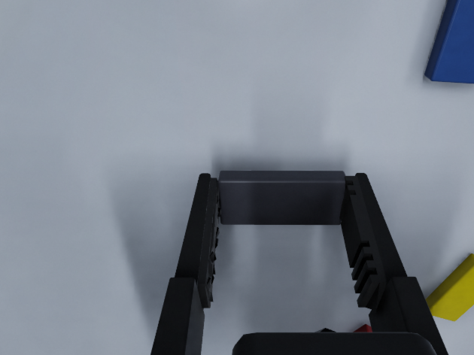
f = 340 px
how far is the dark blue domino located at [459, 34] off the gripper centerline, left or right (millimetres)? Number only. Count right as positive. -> +57
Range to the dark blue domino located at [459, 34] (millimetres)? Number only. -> 111
